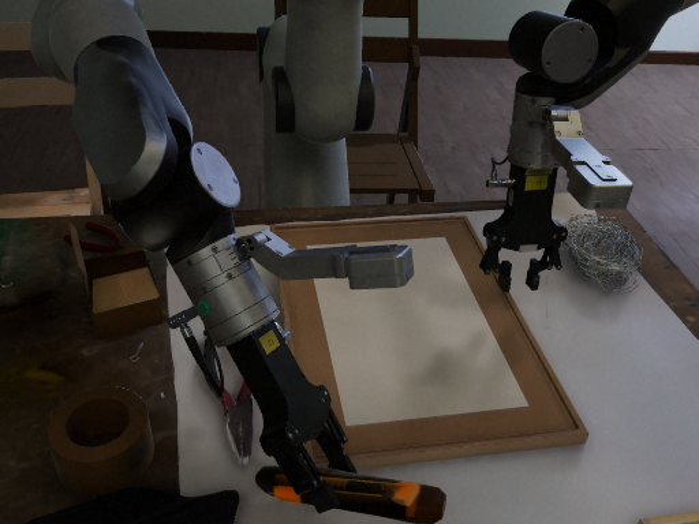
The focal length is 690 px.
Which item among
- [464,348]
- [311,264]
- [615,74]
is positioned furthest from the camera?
[464,348]

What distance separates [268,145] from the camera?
4.423 ft

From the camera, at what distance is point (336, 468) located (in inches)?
22.81

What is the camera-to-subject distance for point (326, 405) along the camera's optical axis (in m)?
0.581

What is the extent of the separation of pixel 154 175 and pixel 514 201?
39.9cm

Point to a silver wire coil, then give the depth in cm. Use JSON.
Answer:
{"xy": [627, 243], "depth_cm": 89.6}

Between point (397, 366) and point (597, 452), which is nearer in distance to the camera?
point (597, 452)

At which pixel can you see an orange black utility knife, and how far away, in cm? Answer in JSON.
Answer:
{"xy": [400, 500], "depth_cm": 53.2}

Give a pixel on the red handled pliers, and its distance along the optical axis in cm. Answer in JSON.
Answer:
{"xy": [93, 225], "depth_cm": 90.5}

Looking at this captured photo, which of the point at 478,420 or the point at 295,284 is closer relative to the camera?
the point at 478,420

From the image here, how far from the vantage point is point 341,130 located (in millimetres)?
1061

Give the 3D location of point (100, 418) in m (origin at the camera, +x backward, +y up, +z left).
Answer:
(-0.640, -0.145, 0.231)

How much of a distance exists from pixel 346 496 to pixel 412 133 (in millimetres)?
1445

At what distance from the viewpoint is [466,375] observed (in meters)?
0.721

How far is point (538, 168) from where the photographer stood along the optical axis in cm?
70.5

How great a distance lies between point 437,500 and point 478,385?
199 mm

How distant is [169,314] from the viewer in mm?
791

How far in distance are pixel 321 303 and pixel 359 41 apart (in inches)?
16.91

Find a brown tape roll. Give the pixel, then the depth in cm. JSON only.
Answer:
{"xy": [82, 466], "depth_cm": 57.4}

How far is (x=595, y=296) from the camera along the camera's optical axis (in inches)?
33.97

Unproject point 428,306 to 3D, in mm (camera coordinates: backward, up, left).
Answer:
(-807, -52, -92)
